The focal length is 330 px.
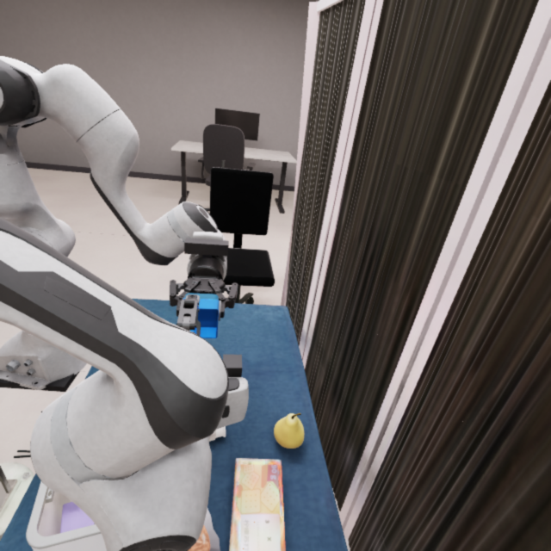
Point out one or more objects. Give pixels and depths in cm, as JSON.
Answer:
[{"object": "yellow pear", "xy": [293, 437], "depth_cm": 72.8}]

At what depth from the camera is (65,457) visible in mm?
260

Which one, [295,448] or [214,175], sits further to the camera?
[214,175]

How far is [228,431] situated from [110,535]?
54.2cm

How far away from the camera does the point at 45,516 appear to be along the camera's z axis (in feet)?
1.630

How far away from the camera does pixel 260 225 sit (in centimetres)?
224.2

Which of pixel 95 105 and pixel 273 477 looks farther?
pixel 273 477

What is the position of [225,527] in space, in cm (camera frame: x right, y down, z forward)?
(-9.3, 47.2, 61.3)

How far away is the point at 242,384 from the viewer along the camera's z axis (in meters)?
0.418

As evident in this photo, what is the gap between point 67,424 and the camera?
264mm

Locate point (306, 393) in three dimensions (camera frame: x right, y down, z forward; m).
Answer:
(0.088, 0.332, 0.916)

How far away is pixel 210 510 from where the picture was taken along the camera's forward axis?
634 millimetres

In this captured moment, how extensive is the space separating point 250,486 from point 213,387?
19.28 inches

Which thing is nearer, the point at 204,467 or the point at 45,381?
the point at 204,467

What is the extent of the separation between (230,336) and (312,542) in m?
0.610

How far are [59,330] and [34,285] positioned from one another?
0.033m

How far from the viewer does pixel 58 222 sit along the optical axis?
2.506 feet

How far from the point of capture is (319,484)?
0.703 m
